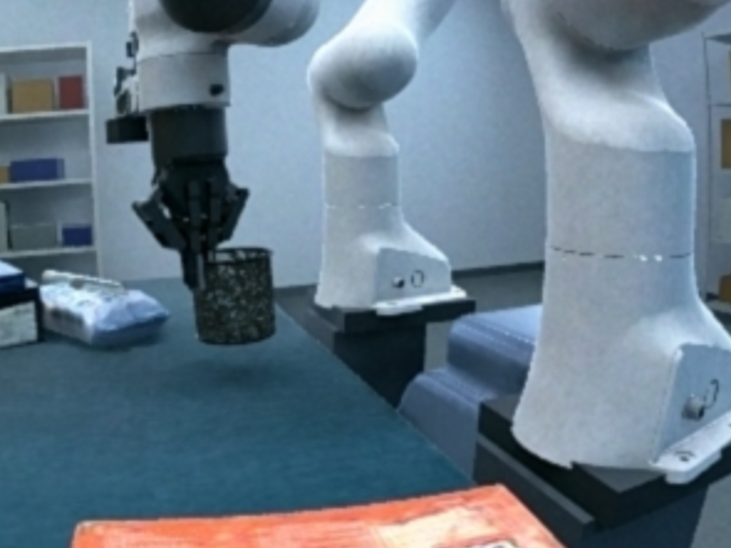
The camera is separated from the black mesh pen holder at (211, 331) by 582 millimetres.
The depth at the light blue wipes pack at (85, 318) is 689 millimetres.
Measured from the camera, the spot at (680, 264) is 373 millimetres away.
In this image, the depth of the spot at (395, 450) is roughly 468 millimetres.
